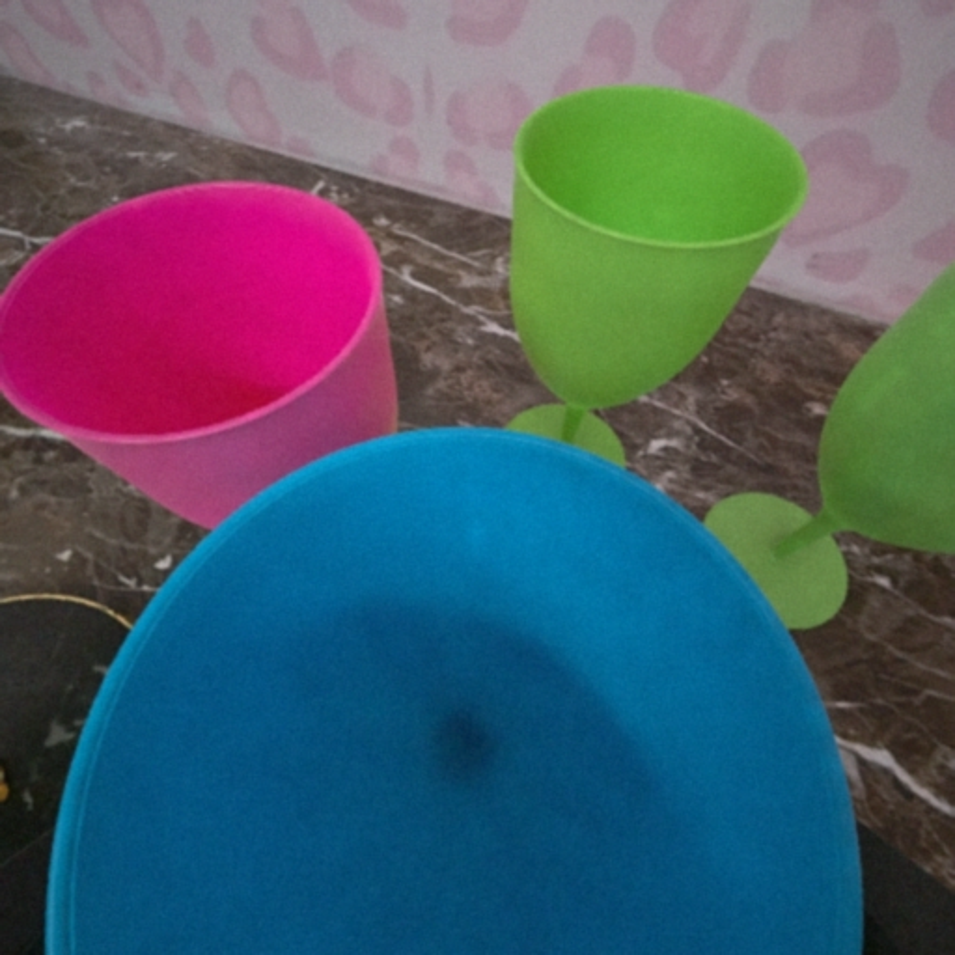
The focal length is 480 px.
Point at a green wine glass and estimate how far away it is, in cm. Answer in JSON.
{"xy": [638, 299], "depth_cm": 13.3}
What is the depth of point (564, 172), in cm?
17.2
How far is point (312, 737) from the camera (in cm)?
10.6
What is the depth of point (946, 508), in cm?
13.4
